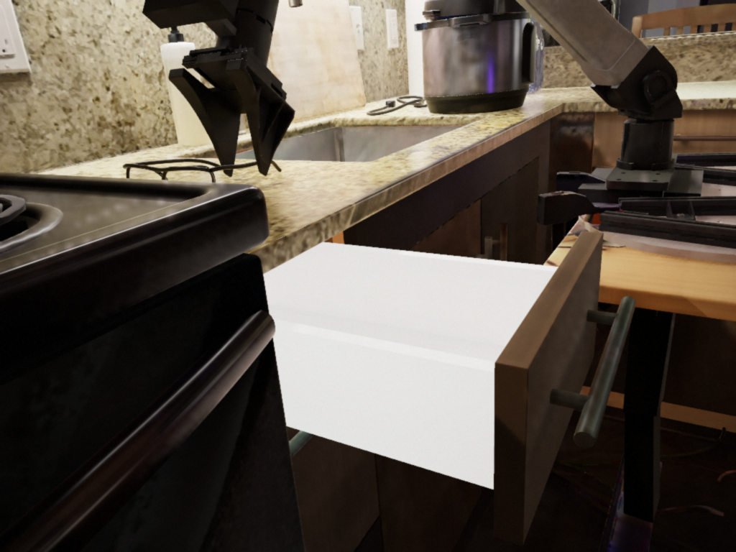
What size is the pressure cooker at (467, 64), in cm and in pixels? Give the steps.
Actual size: about 24.0 cm
Endpoints: (422, 69), (535, 58)
Size in the image = sqrt((535 - 422)^2 + (69 - 58)^2) = 114 px
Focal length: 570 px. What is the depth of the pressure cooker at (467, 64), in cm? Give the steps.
Depth = focal length * actual size / size in the image = 570 * 24.0 / 114 = 120.0 cm
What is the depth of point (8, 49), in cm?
82.0
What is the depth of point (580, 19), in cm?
65.8
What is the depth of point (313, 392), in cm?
42.3
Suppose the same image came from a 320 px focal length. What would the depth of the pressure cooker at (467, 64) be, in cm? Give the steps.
Depth = focal length * actual size / size in the image = 320 * 24.0 / 114 = 67.4 cm
